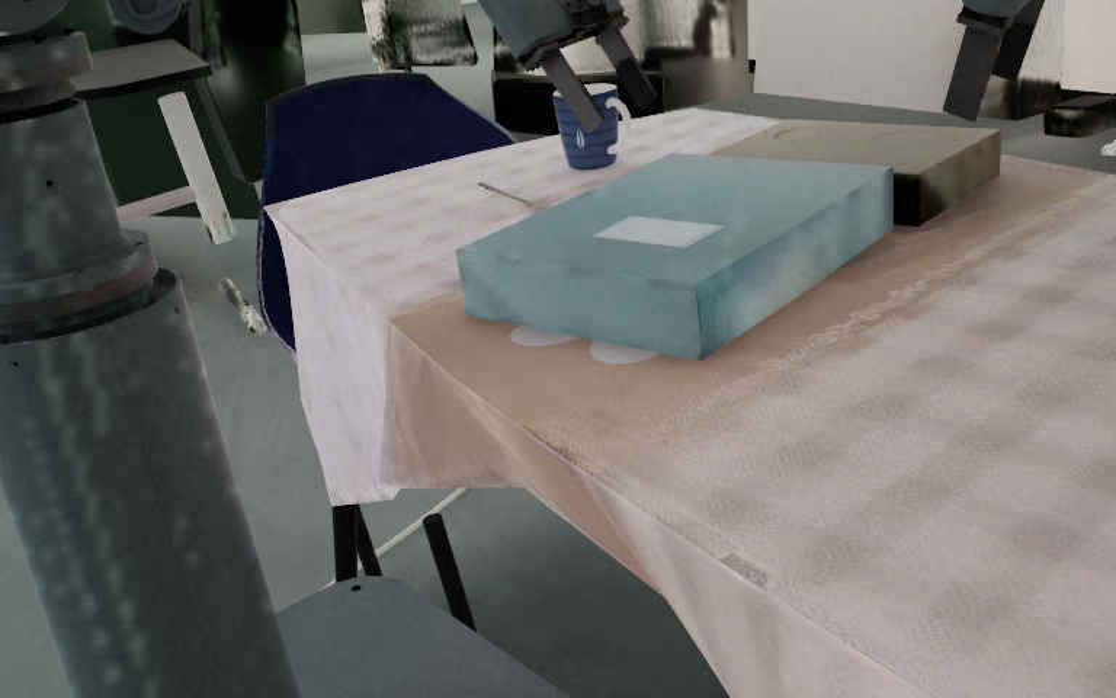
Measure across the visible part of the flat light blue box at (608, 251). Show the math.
Real span ~ 30.7 cm
Edge pixels: (469, 243), (841, 266)
Apparent span = sqrt((841 - 469)**2 + (266 - 243)**2) = 373 px
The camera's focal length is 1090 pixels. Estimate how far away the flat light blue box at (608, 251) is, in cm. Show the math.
Distance = focal length * real span / apparent span = 1090 * 30.7 / 373 = 89.7 cm
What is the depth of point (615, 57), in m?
1.209
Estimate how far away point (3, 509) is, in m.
2.350
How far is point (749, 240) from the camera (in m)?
0.819
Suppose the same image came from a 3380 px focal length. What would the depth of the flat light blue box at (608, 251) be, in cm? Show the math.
Distance = focal length * real span / apparent span = 3380 * 30.7 / 373 = 278.2 cm
